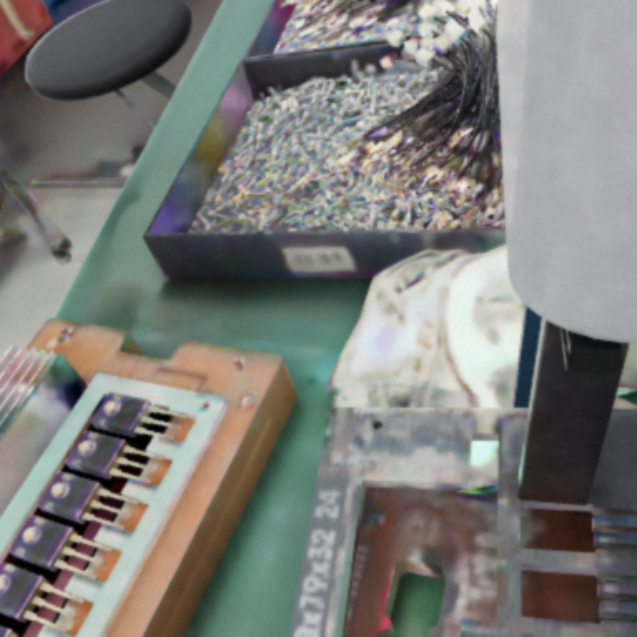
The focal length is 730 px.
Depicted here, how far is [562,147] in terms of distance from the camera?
10.1cm

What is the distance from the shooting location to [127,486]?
27.1 centimetres

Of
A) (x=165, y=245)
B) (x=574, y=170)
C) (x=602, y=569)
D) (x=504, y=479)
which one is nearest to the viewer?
(x=574, y=170)

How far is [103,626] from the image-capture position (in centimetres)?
23.3

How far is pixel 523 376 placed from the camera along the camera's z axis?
238mm

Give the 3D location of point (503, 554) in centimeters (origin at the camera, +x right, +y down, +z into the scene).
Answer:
(5.3, 6.9, 21.1)

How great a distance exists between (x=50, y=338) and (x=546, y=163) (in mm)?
291

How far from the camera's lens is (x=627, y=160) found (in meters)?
0.096

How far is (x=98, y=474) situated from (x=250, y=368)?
7.5cm

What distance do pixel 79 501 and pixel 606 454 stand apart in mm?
186

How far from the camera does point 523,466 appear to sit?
21.1 centimetres

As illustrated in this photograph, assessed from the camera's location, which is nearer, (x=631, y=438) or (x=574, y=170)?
(x=574, y=170)

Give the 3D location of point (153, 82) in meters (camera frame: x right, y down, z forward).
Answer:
(-0.329, -0.465, 1.471)

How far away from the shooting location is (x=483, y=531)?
9.85 inches

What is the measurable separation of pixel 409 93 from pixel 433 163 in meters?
0.073

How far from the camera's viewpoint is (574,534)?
24.3 cm

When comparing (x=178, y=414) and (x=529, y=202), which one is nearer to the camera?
(x=529, y=202)
